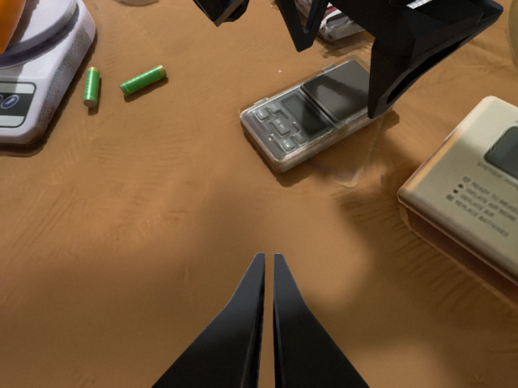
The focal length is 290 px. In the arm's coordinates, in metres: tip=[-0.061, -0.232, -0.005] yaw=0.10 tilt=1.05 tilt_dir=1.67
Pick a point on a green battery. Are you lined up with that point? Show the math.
Green battery: at (93, 72)
Spot straight below the gripper: (269, 293)
Error right in the image ≈ -0.172 m
Error up in the image ≈ 0.192 m
Image right, in the arm's axes = (cos(yaw), sin(yaw)) = (cos(0.10), sin(0.10)) = (0.995, 0.100)
Image up, in the arm's axes = (-sin(yaw), cos(yaw)) = (-0.100, 0.995)
Move = error right · image right + error up · image up = -0.172 · (0.995, 0.100) + 0.192 · (-0.100, 0.995) = (-0.190, 0.174) m
Goal = tip + move = (-0.061, -0.232) + (-0.190, 0.174) = (-0.251, -0.058) m
Length of the move = √((-0.190)² + 0.174²) = 0.258 m
Lined up (within 0.02 m)? 0.258 ≥ 0.02, so no
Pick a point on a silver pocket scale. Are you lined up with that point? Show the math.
Silver pocket scale: at (278, 136)
Spot straight below the gripper: (269, 293)
Error right in the image ≈ 0.004 m
Error up in the image ≈ 0.113 m
Image right, in the arm's axes = (cos(yaw), sin(yaw)) = (cos(0.10), sin(0.10)) = (0.995, 0.100)
Image up, in the arm's axes = (-sin(yaw), cos(yaw)) = (-0.100, 0.995)
Move = error right · image right + error up · image up = 0.004 · (0.995, 0.100) + 0.113 · (-0.100, 0.995) = (-0.007, 0.113) m
Goal = tip + move = (-0.061, -0.232) + (-0.007, 0.113) = (-0.068, -0.119) m
Length of the move = √((-0.007)² + 0.113²) = 0.113 m
Lined up (within 0.02 m)? 0.113 ≥ 0.02, so no
